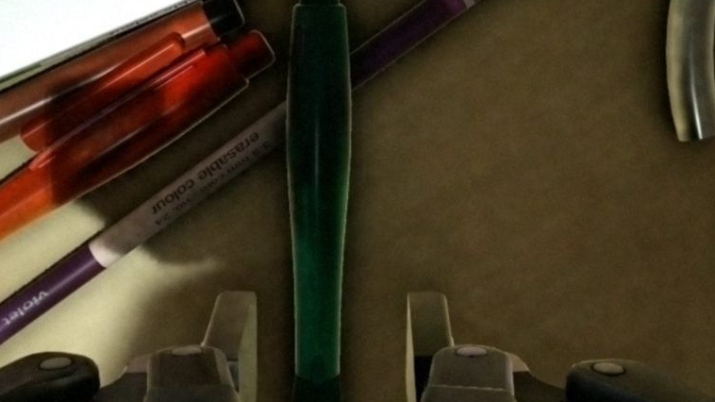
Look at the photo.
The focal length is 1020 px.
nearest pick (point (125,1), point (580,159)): Point (125,1)
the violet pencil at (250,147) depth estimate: 21.5 cm
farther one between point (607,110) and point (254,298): Point (607,110)
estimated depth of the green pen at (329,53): 20.1 cm
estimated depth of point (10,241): 22.5 cm
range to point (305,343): 21.7 cm
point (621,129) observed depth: 22.4 cm
